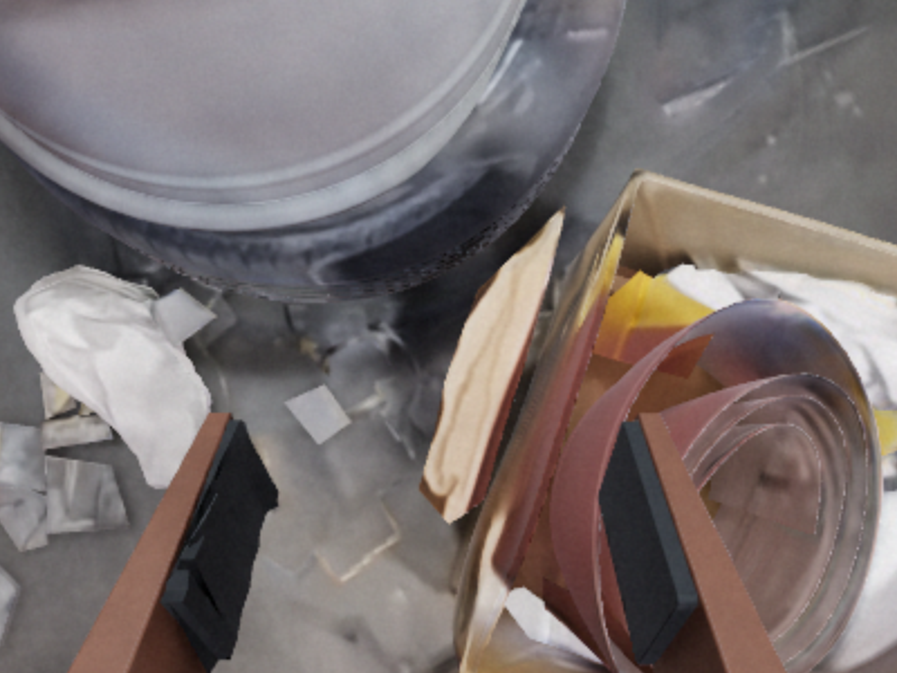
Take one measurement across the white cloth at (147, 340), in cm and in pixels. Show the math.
Actual size ~ 12.5 cm
Opposite edges: (83, 401), (193, 298)
Apparent size = sqrt((193 - 83)**2 + (401 - 298)**2) = 151 px
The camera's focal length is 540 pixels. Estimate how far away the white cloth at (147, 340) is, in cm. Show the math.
Depth = focal length * actual size / apparent size = 540 * 12.5 / 151 = 44.7 cm
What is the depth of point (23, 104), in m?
0.313
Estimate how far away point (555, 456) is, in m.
0.349
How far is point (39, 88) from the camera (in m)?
0.289
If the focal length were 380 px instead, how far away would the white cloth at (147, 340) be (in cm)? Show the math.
Depth = focal length * actual size / apparent size = 380 * 12.5 / 151 = 31.5 cm
